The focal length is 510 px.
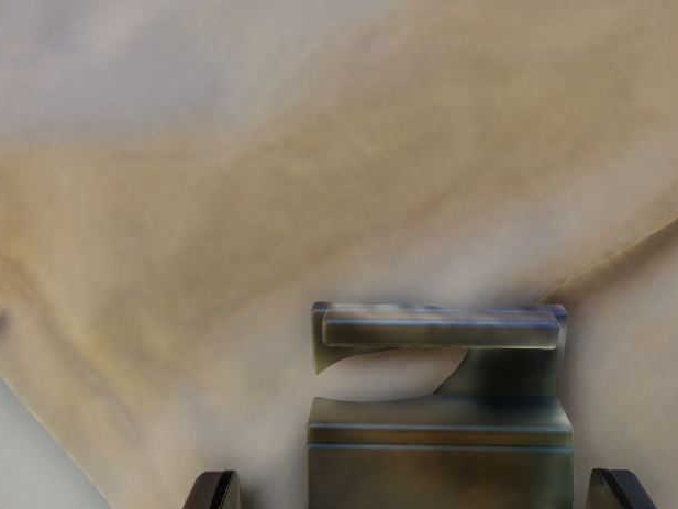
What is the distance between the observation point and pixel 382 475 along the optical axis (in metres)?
0.081

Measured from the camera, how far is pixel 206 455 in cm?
9.7

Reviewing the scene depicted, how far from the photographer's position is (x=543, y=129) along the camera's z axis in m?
0.070

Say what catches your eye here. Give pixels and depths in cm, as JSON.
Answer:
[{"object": "metal bracket", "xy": [502, 502], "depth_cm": 7.9}]

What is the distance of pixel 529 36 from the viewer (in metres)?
0.063

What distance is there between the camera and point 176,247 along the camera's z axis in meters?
0.081

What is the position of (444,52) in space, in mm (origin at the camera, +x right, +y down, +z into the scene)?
(14, -27, 65)

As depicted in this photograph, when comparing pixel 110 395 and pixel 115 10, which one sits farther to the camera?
pixel 110 395

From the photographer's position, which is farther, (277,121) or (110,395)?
(110,395)

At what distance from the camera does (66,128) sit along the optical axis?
74mm

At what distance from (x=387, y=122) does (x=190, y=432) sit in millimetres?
67

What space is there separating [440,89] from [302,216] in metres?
0.028

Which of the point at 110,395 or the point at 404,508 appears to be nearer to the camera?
the point at 404,508

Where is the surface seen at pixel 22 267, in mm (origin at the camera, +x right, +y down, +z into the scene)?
(-52, 2, 91)

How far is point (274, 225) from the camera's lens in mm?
80

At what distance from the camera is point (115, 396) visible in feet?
0.336

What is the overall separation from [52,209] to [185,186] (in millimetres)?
21

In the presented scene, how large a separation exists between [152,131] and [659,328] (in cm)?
8.8
